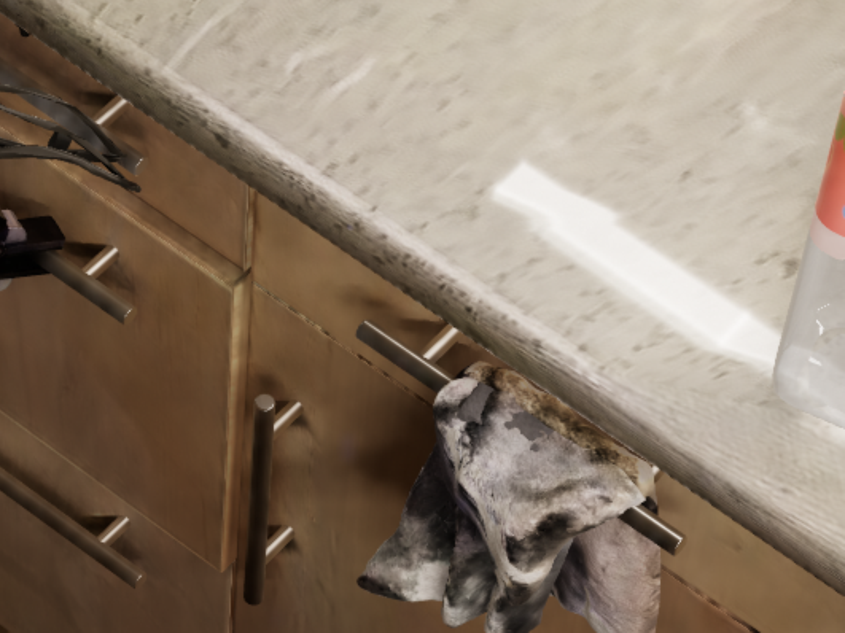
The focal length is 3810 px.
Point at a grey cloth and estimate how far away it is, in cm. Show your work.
Location: (557, 528)
Endpoints: (420, 472), (660, 576)
Size in pixels = sqrt((660 - 420)^2 + (576 - 472)^2) = 262 px
Physical size: about 13.5 cm
Depth = focal length * physical size / size in pixels = 3810 * 13.5 / 262 = 196.3 cm
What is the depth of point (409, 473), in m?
2.08
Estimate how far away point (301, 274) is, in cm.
202.2
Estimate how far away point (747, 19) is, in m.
1.98
